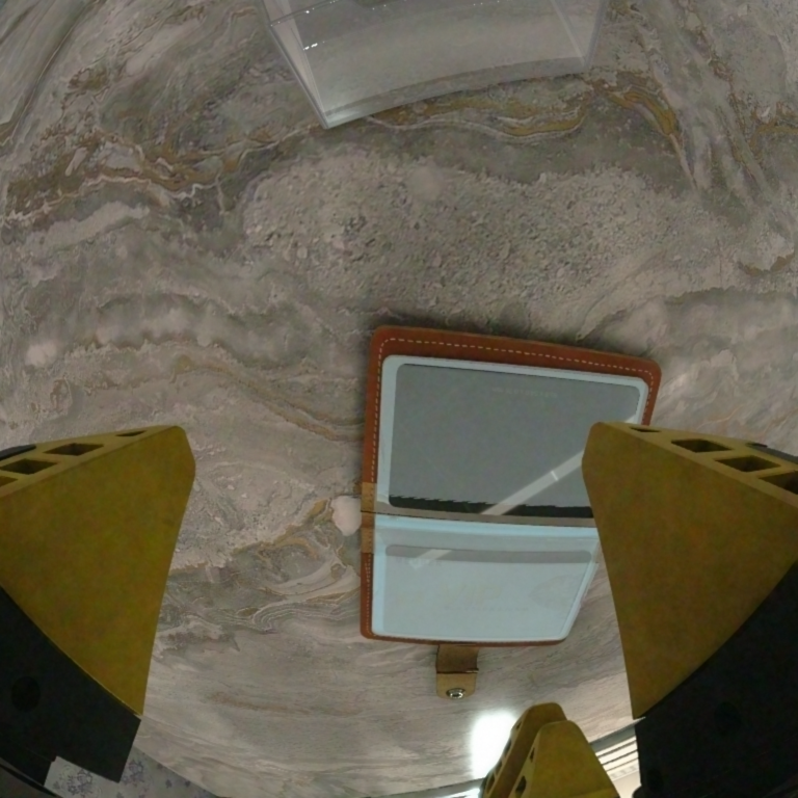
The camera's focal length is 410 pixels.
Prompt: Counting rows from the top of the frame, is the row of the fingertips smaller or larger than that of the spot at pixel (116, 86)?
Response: larger

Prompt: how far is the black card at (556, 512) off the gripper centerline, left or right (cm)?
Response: 6.2 right

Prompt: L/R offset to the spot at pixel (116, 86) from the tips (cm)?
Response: 12.0 left

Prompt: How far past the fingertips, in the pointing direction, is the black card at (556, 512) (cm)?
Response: 3.2

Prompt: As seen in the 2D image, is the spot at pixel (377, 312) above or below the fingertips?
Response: above

